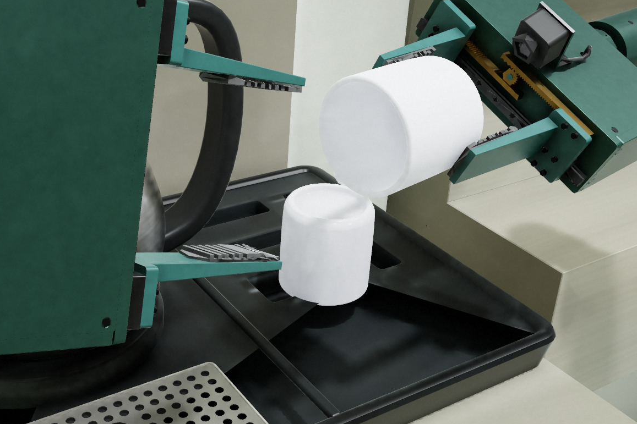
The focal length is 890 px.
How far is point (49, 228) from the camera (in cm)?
33.9
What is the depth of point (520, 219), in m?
0.89
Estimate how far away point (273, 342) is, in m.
0.62
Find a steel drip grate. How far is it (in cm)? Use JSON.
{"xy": [216, 412], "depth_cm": 51.8}
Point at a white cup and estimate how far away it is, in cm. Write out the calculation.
Position in the image: (395, 111)
Edge pixels: (323, 150), (480, 98)
Apparent span = √((480 - 323)² + (150 - 98)²) = 165 px
Actual span ≈ 8.9 cm
Depth = focal length · actual span / apparent span = 890 · 8.9 / 165 = 48.0 cm
